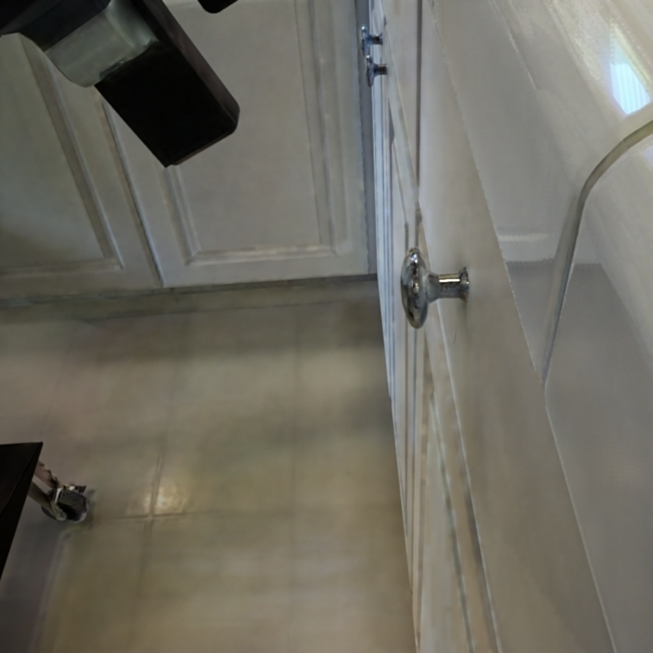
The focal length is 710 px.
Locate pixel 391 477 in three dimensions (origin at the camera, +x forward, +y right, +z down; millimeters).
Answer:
(1128, 104, 240)

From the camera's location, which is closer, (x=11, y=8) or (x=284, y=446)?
(x=11, y=8)

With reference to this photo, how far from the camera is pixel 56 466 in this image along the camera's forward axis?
1197 mm

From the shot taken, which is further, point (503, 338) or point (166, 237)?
point (166, 237)

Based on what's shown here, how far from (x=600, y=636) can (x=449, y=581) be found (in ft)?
0.920

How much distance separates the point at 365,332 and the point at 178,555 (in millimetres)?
535

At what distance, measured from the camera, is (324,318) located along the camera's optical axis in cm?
139.5

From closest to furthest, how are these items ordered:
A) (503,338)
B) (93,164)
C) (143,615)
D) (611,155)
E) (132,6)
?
(611,155) < (132,6) < (503,338) < (143,615) < (93,164)

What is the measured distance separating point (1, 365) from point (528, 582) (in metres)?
1.373

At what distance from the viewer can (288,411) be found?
48.76 inches

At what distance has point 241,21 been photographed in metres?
0.988

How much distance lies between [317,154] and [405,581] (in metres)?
0.667

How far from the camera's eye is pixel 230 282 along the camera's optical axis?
1.331m

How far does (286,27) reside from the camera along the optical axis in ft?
3.263

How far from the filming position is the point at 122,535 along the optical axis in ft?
3.588

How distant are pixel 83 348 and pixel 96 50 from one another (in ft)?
4.381

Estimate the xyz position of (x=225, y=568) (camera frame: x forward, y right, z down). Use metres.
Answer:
(1.042, -0.149, 0.356)

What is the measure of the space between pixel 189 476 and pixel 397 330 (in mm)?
546

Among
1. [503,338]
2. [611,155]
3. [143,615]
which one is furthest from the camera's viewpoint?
[143,615]

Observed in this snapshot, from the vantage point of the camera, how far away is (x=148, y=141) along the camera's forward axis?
16.0cm

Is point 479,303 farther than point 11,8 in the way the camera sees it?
Yes

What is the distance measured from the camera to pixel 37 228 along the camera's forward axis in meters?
1.233

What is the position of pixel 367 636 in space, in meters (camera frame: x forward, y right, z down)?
(0.956, 0.056, 0.418)
